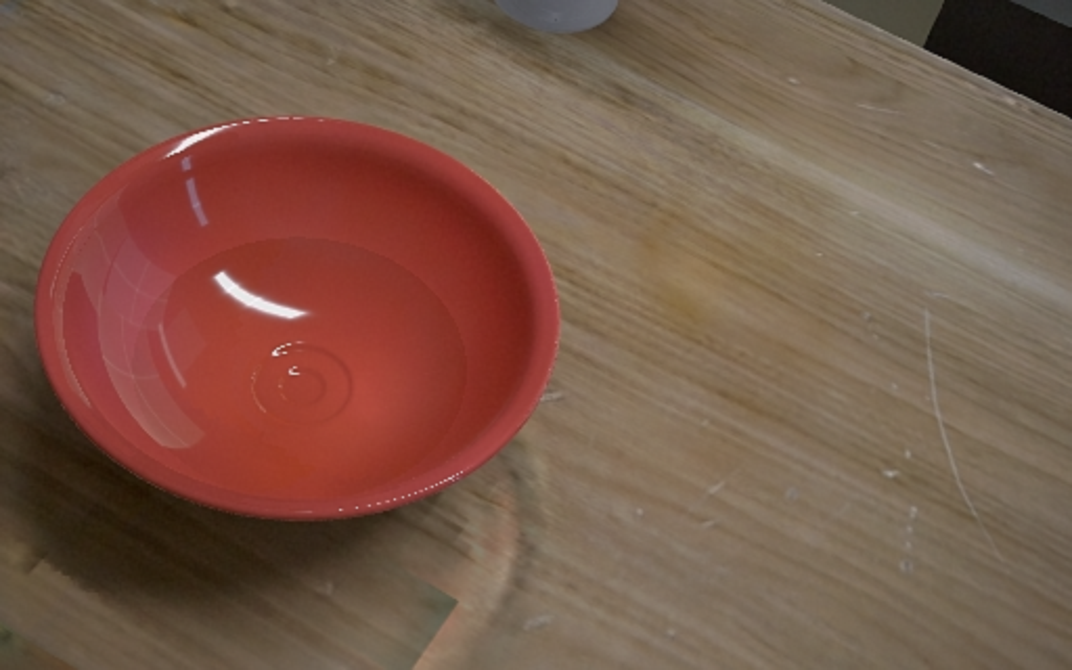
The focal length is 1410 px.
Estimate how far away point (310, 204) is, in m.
0.507
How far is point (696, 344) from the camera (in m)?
0.532
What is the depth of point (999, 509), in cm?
50.6
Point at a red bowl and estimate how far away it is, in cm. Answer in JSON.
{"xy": [315, 258], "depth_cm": 50.9}
